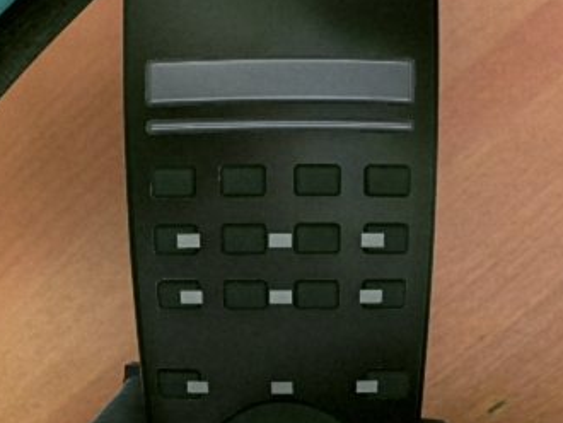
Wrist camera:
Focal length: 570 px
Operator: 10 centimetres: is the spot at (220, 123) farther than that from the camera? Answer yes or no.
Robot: no
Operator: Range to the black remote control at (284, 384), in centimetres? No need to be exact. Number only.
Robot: 8
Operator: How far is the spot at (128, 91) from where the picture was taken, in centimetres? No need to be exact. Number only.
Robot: 7
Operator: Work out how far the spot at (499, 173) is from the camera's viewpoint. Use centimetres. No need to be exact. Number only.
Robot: 13
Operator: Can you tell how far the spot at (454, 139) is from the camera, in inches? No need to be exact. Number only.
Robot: 5
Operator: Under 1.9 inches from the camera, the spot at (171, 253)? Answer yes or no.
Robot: no
